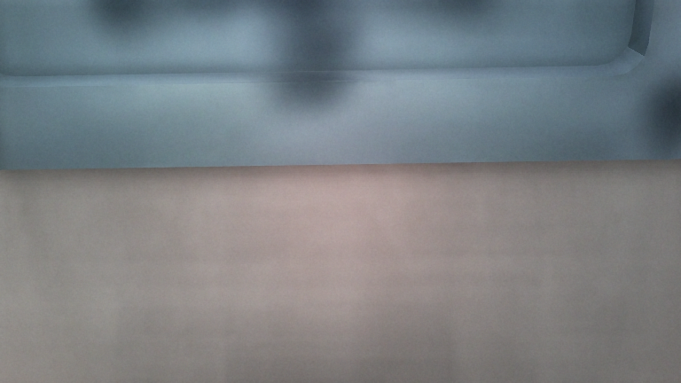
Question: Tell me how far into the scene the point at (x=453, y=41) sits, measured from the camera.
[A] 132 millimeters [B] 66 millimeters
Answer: [B] 66 millimeters

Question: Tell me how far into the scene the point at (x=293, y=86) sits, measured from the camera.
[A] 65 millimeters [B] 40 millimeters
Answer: [A] 65 millimeters

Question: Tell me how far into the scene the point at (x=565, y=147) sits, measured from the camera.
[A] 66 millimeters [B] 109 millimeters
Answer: [A] 66 millimeters

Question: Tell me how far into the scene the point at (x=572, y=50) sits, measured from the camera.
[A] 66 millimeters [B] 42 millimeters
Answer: [A] 66 millimeters

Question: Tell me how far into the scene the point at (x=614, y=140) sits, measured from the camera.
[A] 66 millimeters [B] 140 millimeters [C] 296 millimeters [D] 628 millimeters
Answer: [A] 66 millimeters

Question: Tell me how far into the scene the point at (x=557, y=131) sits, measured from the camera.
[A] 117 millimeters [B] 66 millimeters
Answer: [B] 66 millimeters

